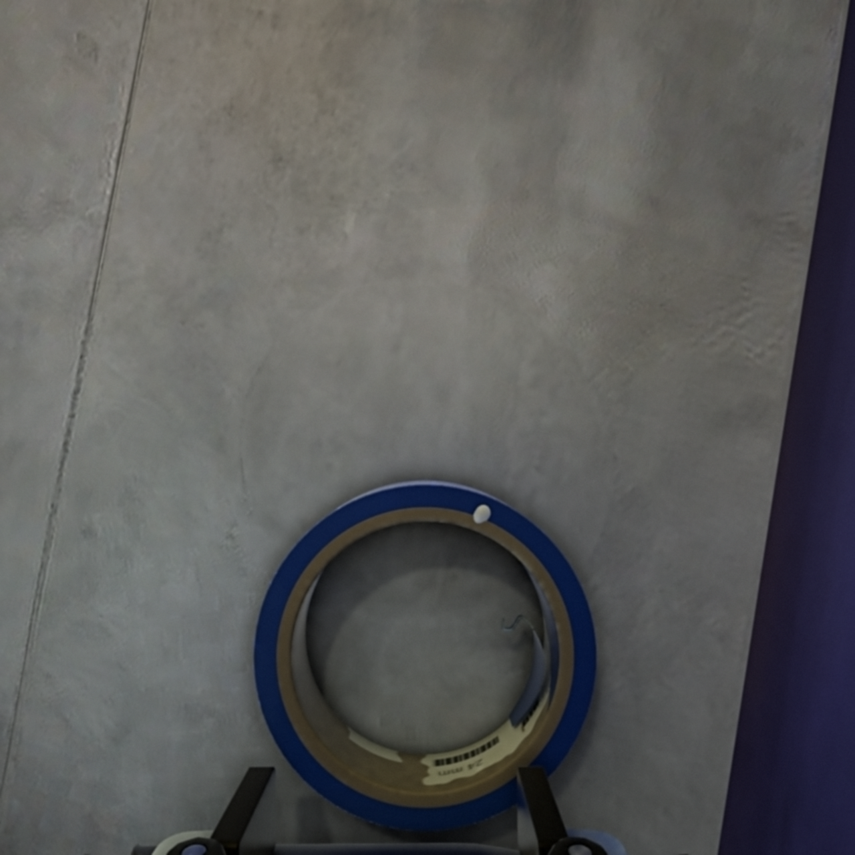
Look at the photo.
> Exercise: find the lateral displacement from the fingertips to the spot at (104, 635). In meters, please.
0.093 m to the left
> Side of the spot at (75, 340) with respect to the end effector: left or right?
left
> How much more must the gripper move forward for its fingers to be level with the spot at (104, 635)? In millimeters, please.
about 24 mm
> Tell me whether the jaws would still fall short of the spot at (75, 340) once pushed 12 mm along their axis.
yes
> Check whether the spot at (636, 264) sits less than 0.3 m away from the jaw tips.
yes
